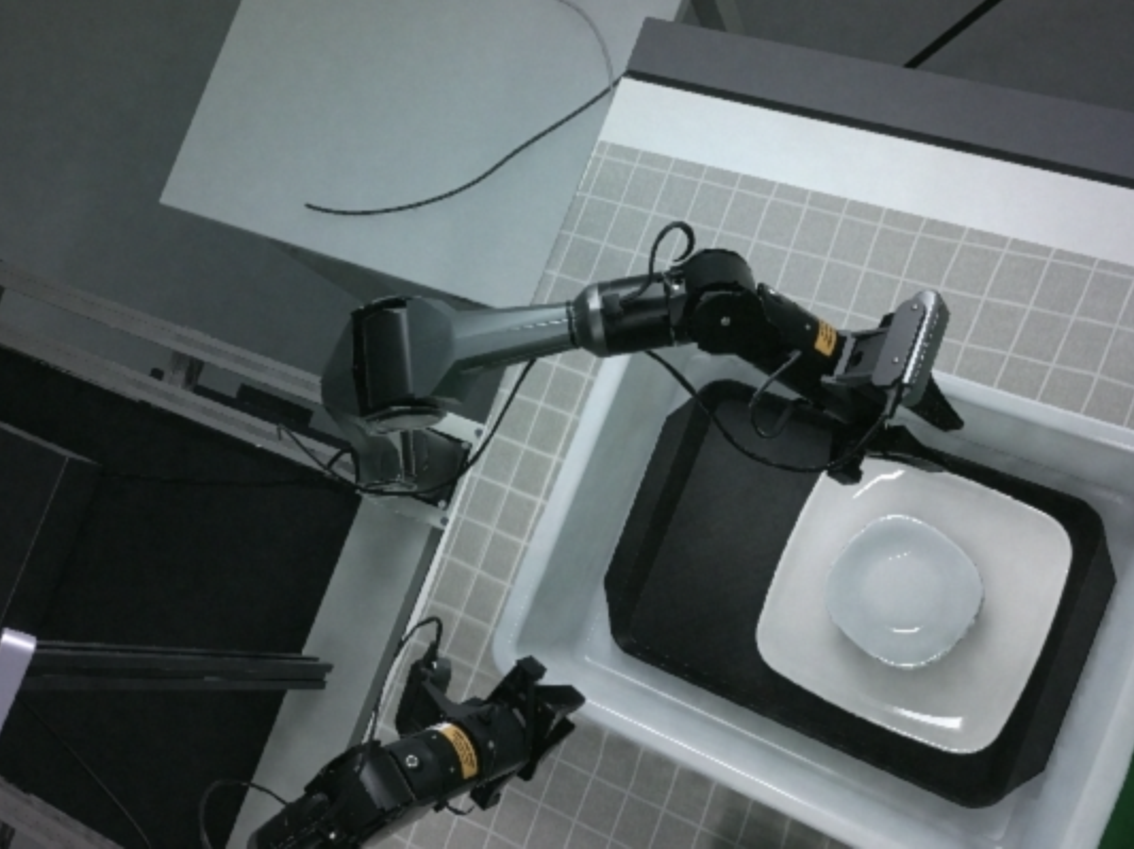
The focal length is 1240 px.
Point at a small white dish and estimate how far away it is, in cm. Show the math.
Location: (881, 596)
Edge pixels: (851, 539), (954, 643)
Size in the image = sqrt((954 - 851)^2 + (643 - 539)^2) = 146 px
Actual size ≈ 12.6 cm
Depth = focal length * actual size / size in the image = 1240 * 12.6 / 146 = 107.0 cm
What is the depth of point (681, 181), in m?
1.333
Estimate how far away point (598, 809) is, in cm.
123.1
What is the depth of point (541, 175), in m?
1.539
